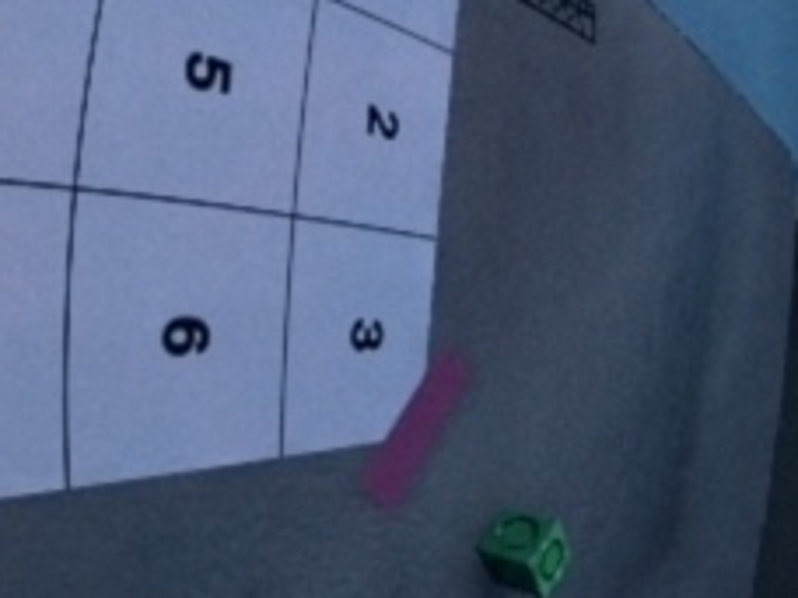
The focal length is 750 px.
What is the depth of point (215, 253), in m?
0.160
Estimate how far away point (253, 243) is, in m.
0.168
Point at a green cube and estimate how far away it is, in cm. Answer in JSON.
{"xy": [540, 561], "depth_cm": 25.4}
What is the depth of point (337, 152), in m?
0.185
